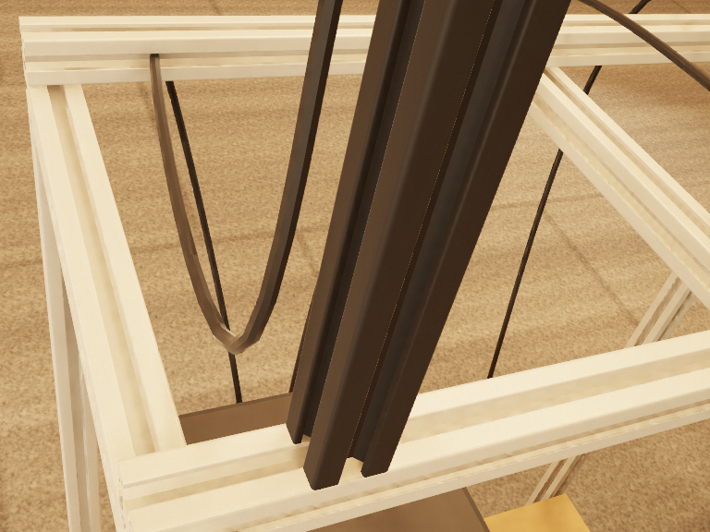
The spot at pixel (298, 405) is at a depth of 0.184 meters.
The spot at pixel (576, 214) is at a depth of 1.552 meters.
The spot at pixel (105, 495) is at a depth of 0.940 meters.
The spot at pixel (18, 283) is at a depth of 1.155 meters.
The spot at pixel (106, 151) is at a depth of 1.417 meters.
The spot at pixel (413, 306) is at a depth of 0.156 meters.
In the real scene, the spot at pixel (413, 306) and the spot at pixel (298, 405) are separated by 0.045 meters, point to point.
